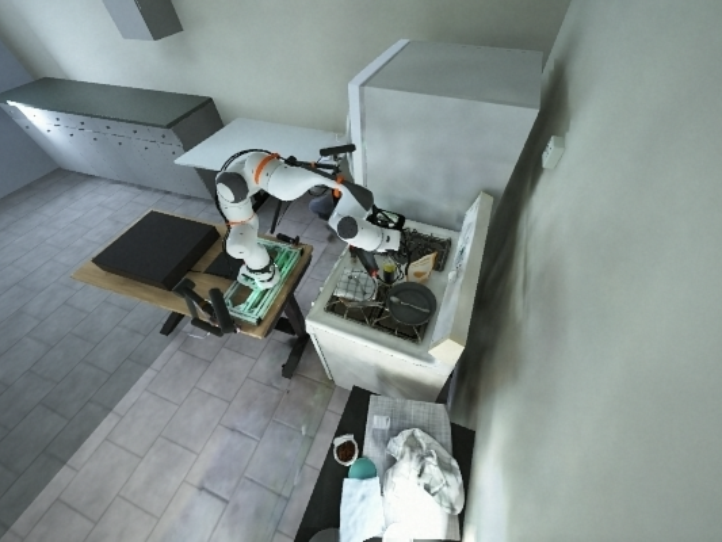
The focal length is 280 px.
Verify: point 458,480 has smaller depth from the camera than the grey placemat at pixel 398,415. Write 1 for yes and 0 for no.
1

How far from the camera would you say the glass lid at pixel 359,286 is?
Roughly 1173 millimetres.

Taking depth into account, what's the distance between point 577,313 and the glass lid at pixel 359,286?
Roughly 757 millimetres.

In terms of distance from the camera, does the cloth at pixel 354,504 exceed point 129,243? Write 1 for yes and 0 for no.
0

